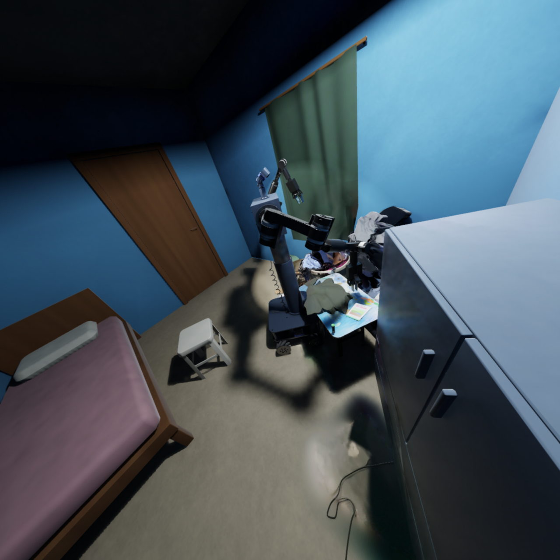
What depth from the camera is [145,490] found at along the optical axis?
3.615 ft

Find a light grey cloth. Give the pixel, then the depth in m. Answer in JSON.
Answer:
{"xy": [361, 231], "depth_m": 1.490}

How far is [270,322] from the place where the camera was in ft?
5.420

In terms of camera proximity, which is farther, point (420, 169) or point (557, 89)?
point (420, 169)

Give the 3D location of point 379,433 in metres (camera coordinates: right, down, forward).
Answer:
(0.609, 0.943, 1.037)

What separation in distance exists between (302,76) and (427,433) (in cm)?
241.8

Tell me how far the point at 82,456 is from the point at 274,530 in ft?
3.553

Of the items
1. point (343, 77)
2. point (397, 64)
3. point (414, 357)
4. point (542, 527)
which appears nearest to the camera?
point (542, 527)

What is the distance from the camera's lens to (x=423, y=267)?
457mm

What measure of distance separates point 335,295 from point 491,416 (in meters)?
0.964

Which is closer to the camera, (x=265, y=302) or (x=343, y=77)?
(x=343, y=77)

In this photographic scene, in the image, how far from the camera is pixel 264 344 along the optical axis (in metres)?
1.790

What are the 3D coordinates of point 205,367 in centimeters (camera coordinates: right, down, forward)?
(-76.8, 90.4, 174.5)

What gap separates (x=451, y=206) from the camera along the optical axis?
4.427 ft

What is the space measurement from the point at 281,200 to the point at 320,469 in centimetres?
261.4

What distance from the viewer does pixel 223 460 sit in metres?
1.122

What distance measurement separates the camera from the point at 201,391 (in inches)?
60.86

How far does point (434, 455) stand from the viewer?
442 millimetres
